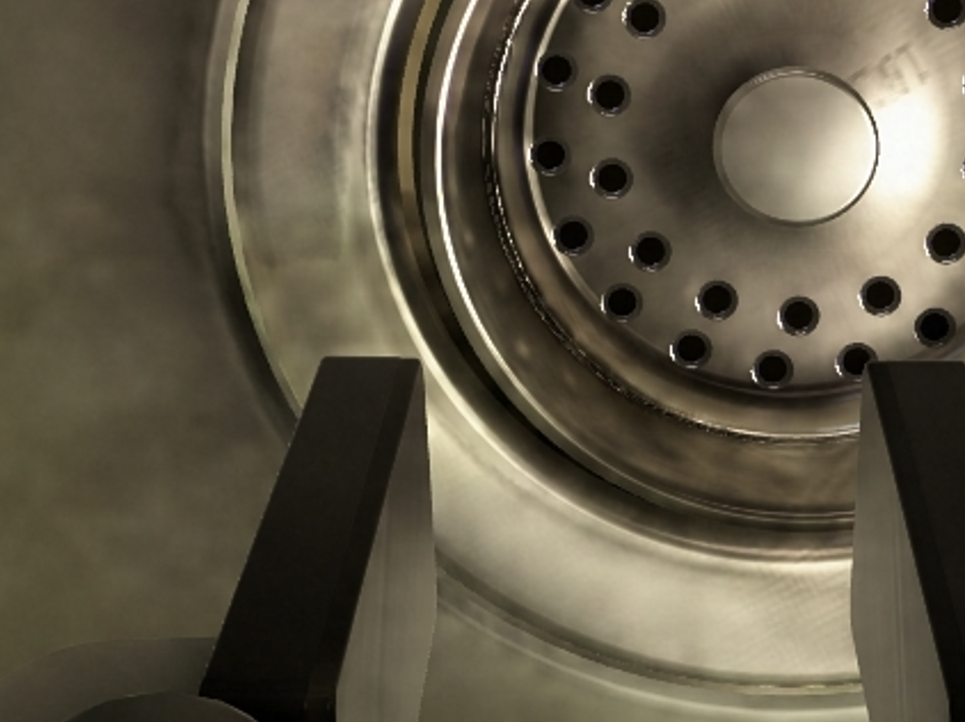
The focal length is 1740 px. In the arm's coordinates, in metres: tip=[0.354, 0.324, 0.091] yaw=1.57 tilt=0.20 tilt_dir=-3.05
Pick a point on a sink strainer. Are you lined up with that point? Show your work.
Sink strainer: at (627, 92)
Going straight down, the gripper lands at: (660, 235)
Gap right in the picture ≈ -0.004 m
Gap up in the picture ≈ 0.017 m
Picture right, in the arm's axes = (cos(yaw), sin(yaw)) = (cos(1.57), sin(1.57)) = (0.001, 1.000)
Picture up, in the arm's axes = (-sin(yaw), cos(yaw)) = (-1.000, 0.001)
Move = gap right · picture right + gap up · picture up = -0.004 · (0.001, 1.000) + 0.017 · (-1.000, 0.001) = (-0.017, -0.004) m
New position = tip + move = (0.354, 0.324) + (-0.017, -0.004) = (0.337, 0.320) m
Length of the move = √((-0.017)² + (-0.004)²) = 0.017 m
Lined up (within 0.02 m)? 0.017 < 0.02, so yes
